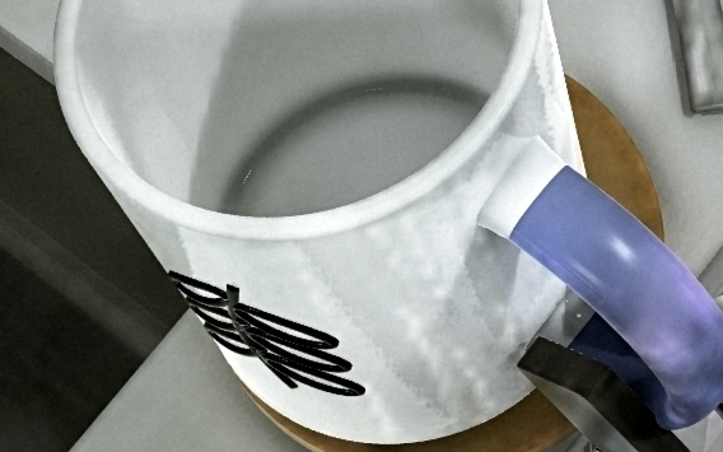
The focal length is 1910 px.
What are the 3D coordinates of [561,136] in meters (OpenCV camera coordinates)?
(0.034, -0.015, 0.322)

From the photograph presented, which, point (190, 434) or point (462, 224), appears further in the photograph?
point (190, 434)

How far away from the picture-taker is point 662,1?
42.6cm

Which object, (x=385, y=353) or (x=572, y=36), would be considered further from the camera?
(x=572, y=36)

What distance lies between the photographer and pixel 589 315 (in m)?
0.353

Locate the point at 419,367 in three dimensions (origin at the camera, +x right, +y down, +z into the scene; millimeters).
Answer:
(10, 25, 337)

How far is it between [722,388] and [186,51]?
11.6cm

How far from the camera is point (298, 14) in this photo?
1.208 feet

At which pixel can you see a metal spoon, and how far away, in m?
(698, 14), 0.420 m

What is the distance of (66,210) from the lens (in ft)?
1.972

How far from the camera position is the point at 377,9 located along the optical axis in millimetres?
370

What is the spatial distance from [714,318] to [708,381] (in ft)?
0.036

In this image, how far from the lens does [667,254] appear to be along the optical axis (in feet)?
0.987

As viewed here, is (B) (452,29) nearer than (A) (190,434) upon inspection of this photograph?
Yes

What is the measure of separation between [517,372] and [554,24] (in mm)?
101

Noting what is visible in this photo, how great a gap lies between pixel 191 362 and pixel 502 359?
0.282ft

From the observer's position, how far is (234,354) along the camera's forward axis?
354 mm

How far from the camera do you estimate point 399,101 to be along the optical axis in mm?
395
